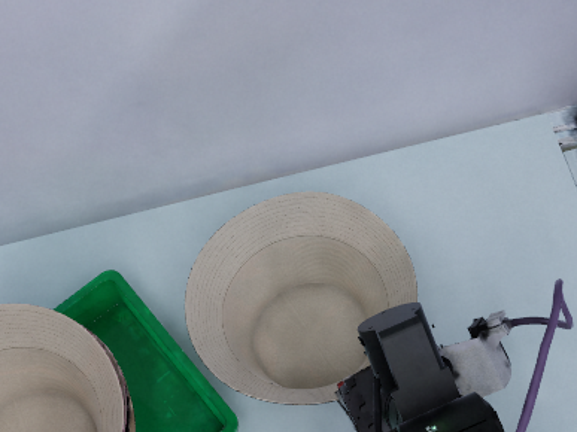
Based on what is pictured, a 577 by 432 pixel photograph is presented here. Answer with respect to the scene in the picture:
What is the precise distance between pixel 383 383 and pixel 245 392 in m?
0.235

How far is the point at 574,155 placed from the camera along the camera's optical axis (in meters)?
1.280

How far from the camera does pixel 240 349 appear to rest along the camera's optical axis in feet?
3.744

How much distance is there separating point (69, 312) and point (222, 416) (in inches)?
8.80

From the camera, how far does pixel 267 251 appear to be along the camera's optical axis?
45.71 inches

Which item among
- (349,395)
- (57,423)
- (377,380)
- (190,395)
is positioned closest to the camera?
(377,380)

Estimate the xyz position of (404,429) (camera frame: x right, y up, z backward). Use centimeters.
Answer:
(8.8, -16.1, -76.7)

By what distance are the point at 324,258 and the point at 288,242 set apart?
0.049 m

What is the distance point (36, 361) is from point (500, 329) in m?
0.483

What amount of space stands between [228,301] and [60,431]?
22.3 centimetres

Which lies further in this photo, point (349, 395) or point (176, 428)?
point (176, 428)

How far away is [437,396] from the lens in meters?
0.809

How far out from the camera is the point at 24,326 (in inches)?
41.38

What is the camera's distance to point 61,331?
1.039m

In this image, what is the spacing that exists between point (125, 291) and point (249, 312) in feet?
0.470

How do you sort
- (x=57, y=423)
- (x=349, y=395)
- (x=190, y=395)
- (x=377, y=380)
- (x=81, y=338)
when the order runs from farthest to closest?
(x=190, y=395) → (x=57, y=423) → (x=81, y=338) → (x=349, y=395) → (x=377, y=380)

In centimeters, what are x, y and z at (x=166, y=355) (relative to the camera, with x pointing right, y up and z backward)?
(-14.2, -16.3, -120.4)

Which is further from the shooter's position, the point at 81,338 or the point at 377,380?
the point at 81,338

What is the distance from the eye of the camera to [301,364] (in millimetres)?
1168

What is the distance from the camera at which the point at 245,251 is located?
1.146 metres

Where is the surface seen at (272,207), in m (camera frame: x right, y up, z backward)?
(-0.018, 0.009, -1.139)

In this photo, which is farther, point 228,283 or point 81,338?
point 228,283

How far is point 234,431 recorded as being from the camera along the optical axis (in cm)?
109.8
